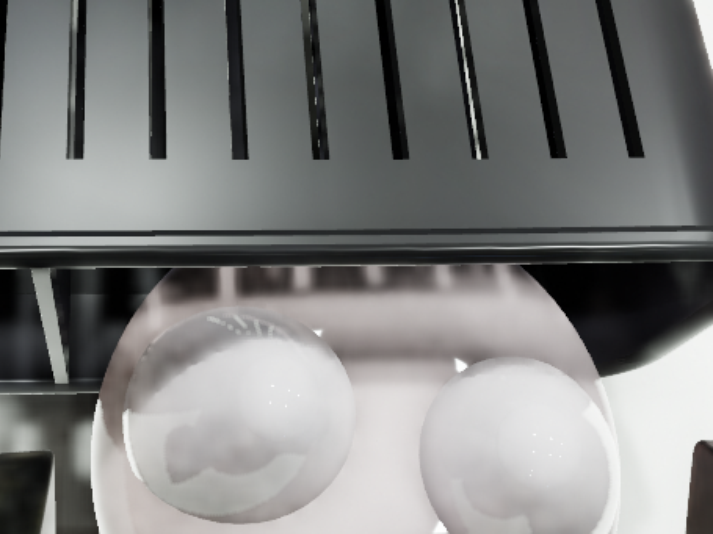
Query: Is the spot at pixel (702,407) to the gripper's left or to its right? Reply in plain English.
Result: I'd say right.
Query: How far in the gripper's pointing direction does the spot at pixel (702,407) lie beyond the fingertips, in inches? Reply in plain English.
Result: Around 1.1 inches forward.
